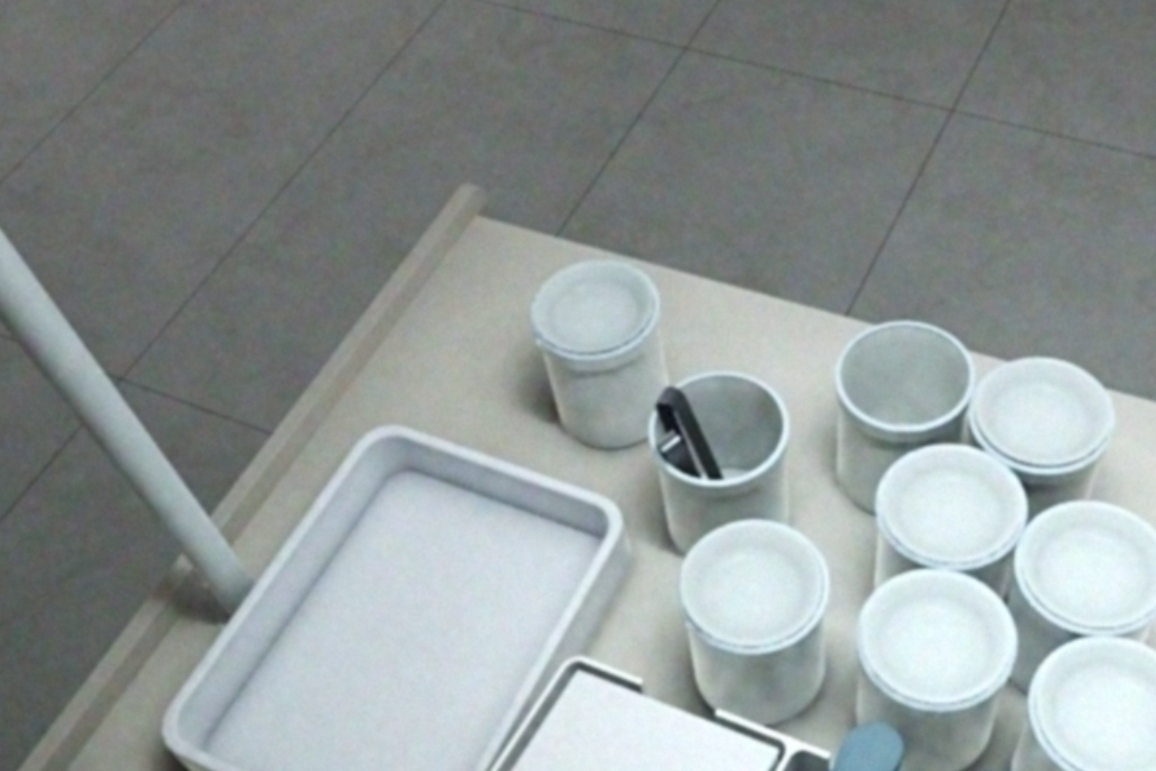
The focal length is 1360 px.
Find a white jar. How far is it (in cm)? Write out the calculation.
Location: (956, 737)
Opposite edges: (860, 674), (1009, 674)
Apparent size = 1009 - 860 = 149 px
Actual size ~ 9.9 cm
Depth = focal length * actual size / apparent size = 1360 * 9.9 / 149 = 90.4 cm
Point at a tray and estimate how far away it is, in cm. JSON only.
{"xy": [363, 745], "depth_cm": 104.9}
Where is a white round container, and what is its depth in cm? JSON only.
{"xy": [1116, 683], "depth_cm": 89.9}
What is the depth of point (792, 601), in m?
0.954
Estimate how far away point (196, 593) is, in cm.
114.3
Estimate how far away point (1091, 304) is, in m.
2.438
